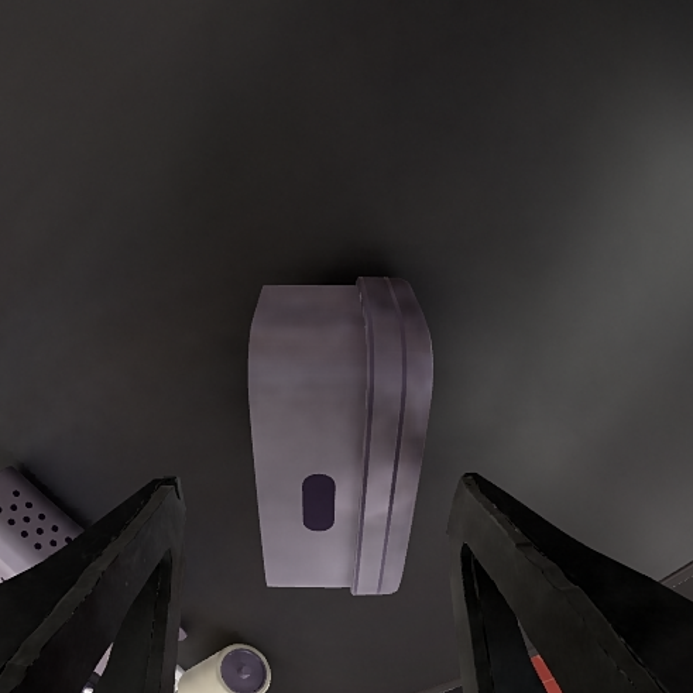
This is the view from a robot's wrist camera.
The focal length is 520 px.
> what depth is the spot at (x=163, y=450) at
Answer in mm. Just the number.
182
> Report the distance the cream lint roller located at (x=230, y=668) lies ahead of the fingertips along the gripper's heading. Answer in mm. Just the number.
46
> Is the gripper more to the left than the spot at (x=163, y=450) is? Return a boolean.
False
> left or right for the cream lint roller located at (x=230, y=668)
left
> Check the distance from my fingertips to the spot at (x=647, y=422). Answer in mm. Just the number.
87
